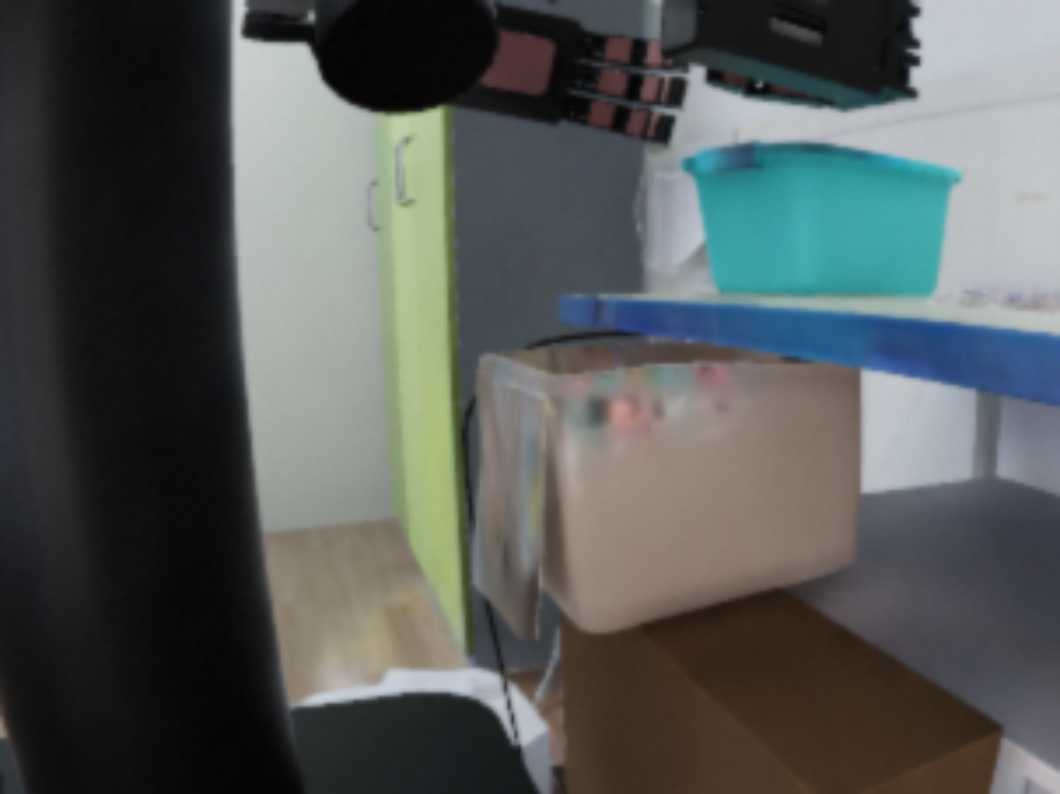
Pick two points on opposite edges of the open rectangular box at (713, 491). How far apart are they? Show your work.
Actual span ≈ 24.0 cm
Edges: (476, 491), (860, 491)
Apparent span = 860 − 476 = 384 px
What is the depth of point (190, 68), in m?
0.331
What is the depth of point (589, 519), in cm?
42.8
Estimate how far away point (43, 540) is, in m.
0.330
